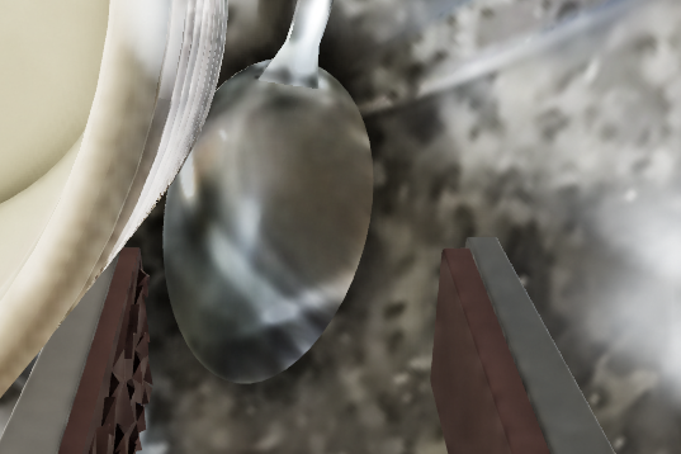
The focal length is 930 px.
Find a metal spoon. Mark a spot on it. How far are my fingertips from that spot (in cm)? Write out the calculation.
Where the fingertips would meet: at (294, 315), depth ~ 11.2 cm
Metal spoon: at (292, 226), depth ~ 13.0 cm
Forward = object depth - fingertip depth = 13.0 - 11.2 = 1.8 cm
Right of the fingertips ~ 0.0 cm
Down from the fingertips ~ -1.1 cm
Distance = sqrt(forward**2 + right**2 + down**2) = sqrt(1.8**2 + 0.0**2 + (-1.1)**2) = 2.1 cm
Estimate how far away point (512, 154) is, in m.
0.129
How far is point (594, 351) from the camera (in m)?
0.135
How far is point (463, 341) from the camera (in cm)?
9.6
